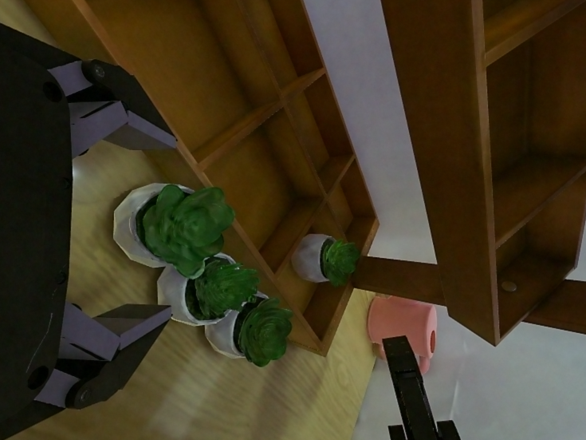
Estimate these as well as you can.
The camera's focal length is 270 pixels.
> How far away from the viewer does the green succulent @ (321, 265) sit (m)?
0.338
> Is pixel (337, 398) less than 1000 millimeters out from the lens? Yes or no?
Yes
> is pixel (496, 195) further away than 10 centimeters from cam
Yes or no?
Yes
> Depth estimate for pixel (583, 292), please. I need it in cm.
26.6
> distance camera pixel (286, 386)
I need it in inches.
14.4
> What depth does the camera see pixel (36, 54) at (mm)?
78
